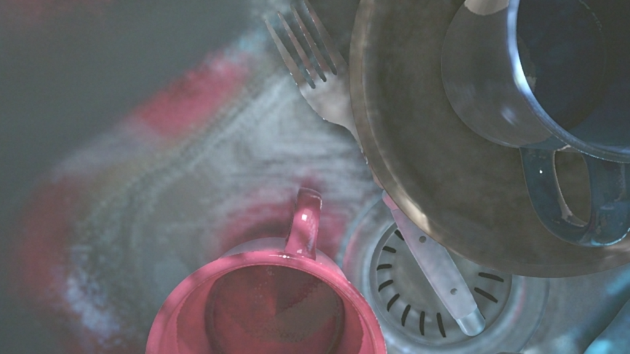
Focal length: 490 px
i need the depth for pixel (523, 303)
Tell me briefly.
265 mm, roughly.

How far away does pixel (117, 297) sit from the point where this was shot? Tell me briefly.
257 mm from the camera.

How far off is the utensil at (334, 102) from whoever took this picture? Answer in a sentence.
I'd estimate 251 mm.

